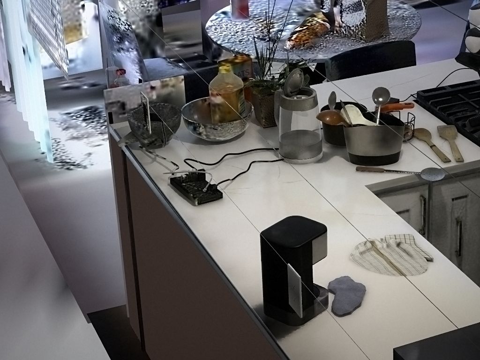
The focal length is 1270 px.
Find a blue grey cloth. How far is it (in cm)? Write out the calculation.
Position in the image: (344, 303)
Opposite edges: (334, 296), (366, 291)
Size in pixels = sqrt((366 - 334)^2 + (296 - 291)^2) = 32 px
Actual size: about 9.7 cm
Depth = focal length * actual size / size in pixels = 1270 * 9.7 / 32 = 385.0 cm
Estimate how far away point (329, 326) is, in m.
3.501
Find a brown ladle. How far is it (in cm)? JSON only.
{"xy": [324, 118], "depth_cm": 430.0}
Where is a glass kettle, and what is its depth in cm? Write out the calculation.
Position in the image: (295, 142)
Opposite edges: (291, 70), (301, 159)
Size in pixels = sqrt((301 - 291)^2 + (159 - 70)^2) = 90 px
Actual size: about 31.3 cm
Depth = focal length * actual size / size in pixels = 1270 * 31.3 / 90 = 441.7 cm
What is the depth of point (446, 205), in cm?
447.2
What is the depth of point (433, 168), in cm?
436.4
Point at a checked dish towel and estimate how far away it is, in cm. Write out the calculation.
Position in the image: (378, 262)
Opposite edges: (353, 251), (427, 262)
Size in pixels = sqrt((427 - 353)^2 + (262 - 251)^2) = 75 px
Actual size: about 22.4 cm
Depth = focal length * actual size / size in pixels = 1270 * 22.4 / 75 = 379.3 cm
